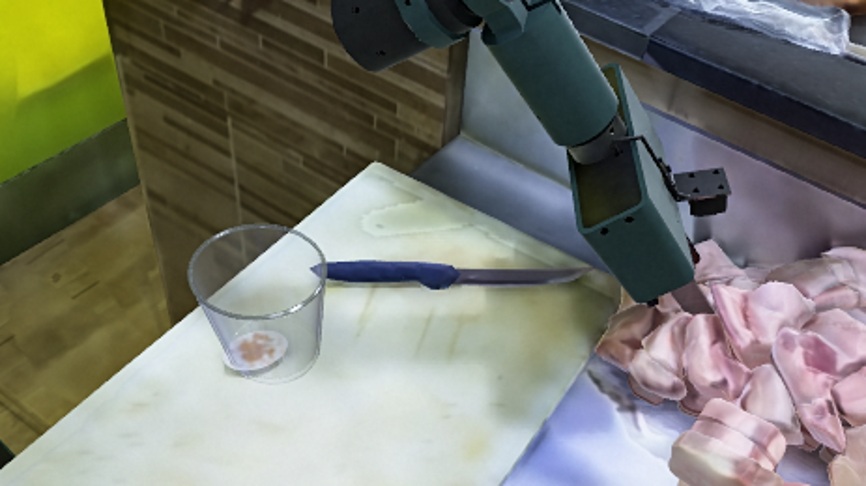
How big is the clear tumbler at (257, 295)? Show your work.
Real span ≈ 10.5 cm
Edges: (257, 224), (257, 381)
Apparent span = 381 − 224 = 157 px
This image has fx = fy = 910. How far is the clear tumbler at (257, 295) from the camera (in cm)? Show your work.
Depth = focal length × real span / apparent span = 910 × 10.5 / 157 = 60.9 cm
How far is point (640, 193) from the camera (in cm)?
52.2
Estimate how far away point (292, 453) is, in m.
0.588
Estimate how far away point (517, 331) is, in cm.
67.8
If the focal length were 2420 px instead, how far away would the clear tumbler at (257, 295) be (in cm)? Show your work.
Depth = focal length × real span / apparent span = 2420 × 10.5 / 157 = 161.8 cm
